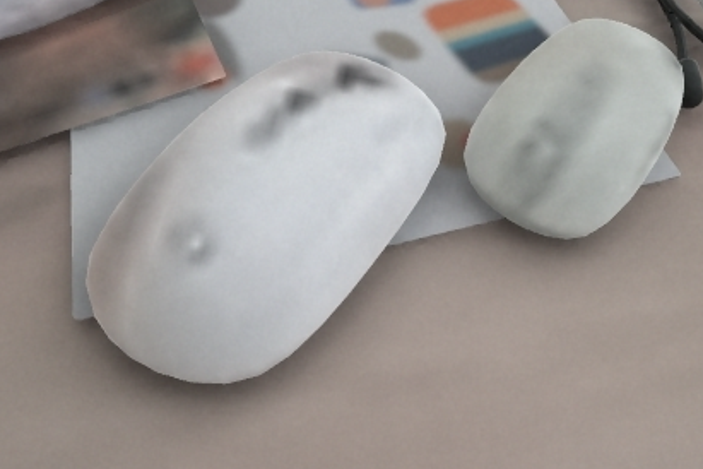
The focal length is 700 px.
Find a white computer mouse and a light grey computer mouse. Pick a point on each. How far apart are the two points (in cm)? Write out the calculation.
White computer mouse: at (271, 257), depth: about 17.6 cm
Light grey computer mouse: at (580, 110), depth: about 22.6 cm
Difference in the image plane: about 9.8 cm
Depth difference = 22.6 - 17.6 = 5.0 cm
Total distance = sqrt(difference in the image plane^2 + depth difference^2) = sqrt(9.8^2 + 5.0^2) = 11.0 cm
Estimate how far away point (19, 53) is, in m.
0.229
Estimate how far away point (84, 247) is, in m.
0.204
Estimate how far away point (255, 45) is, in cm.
27.1
